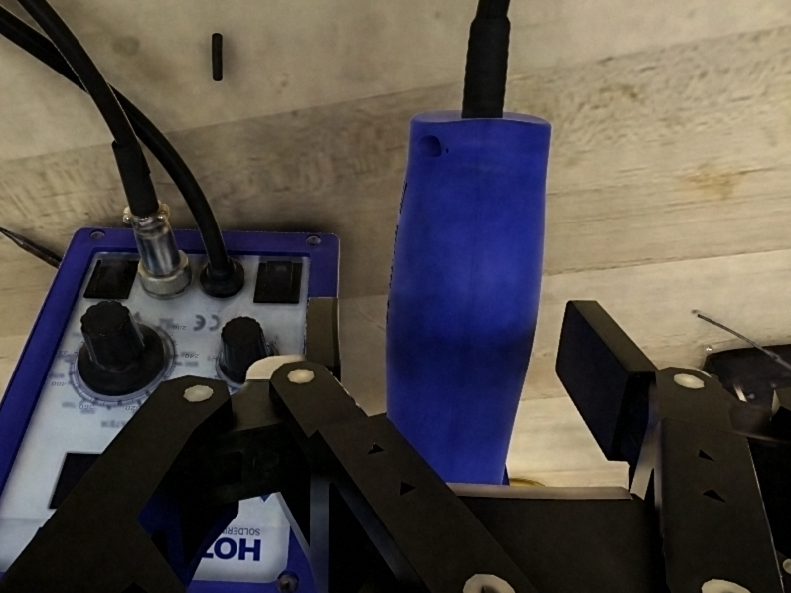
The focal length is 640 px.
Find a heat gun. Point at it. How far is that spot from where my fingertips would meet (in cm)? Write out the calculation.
Where the fingertips would meet: pixel (445, 326), depth ≈ 16.8 cm
Heat gun: pixel (459, 266), depth ≈ 13.7 cm
Ahead = object depth − fingertip depth = 13.7 − 16.8 = -3.1 cm
Right of the fingertips ≈ -0.3 cm
Down from the fingertips ≈ -1.4 cm
Distance = √(ahead² + right² + down²) = √((-3.1)² + (-0.3)² + (-1.4)²) = 3.4 cm
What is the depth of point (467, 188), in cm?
14.0
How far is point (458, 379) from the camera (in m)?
0.15
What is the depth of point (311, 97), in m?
0.20
